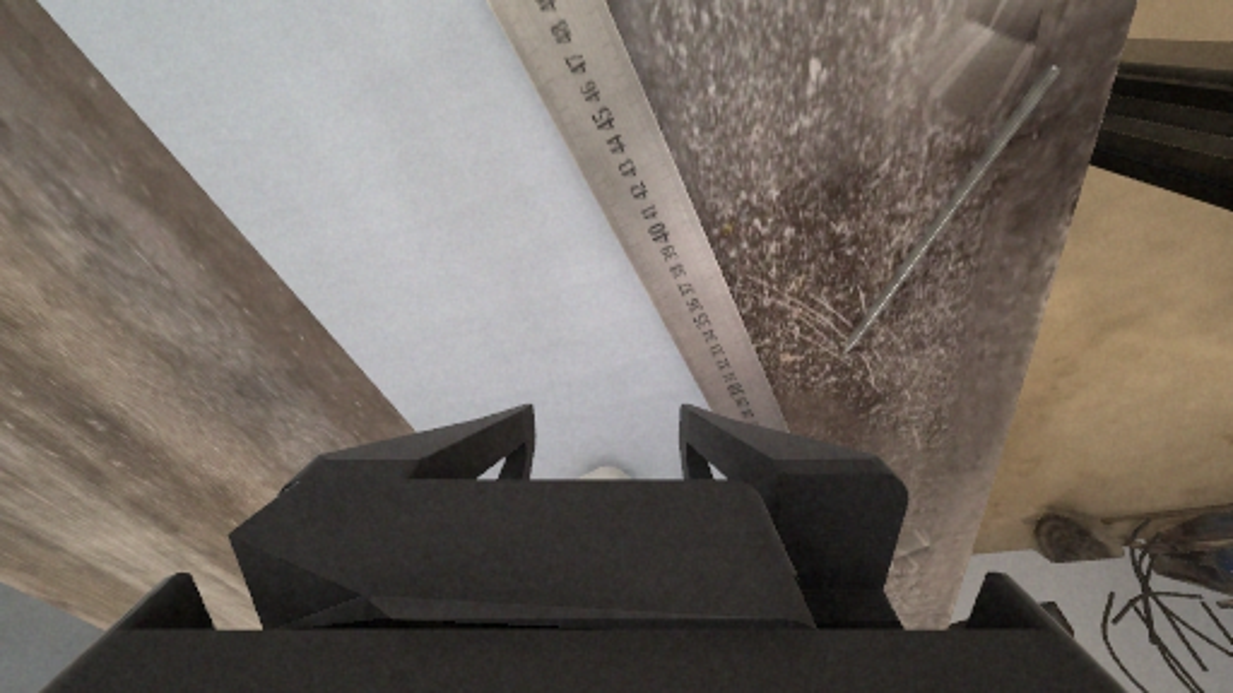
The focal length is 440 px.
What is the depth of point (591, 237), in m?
0.198
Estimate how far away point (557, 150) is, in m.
0.177
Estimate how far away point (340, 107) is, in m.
0.171
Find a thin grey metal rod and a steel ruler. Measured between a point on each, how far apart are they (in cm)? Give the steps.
Thin grey metal rod: at (969, 184), depth ≈ 17.4 cm
Steel ruler: at (559, 63), depth ≈ 15.7 cm
Offset in the image plane ≈ 16.2 cm
Depth offset = 17.4 - 15.7 = 1.7 cm
Total distance = √(offset in the image plane² + depth offset²) = √(16.2² + 1.7²) = 16.3 cm
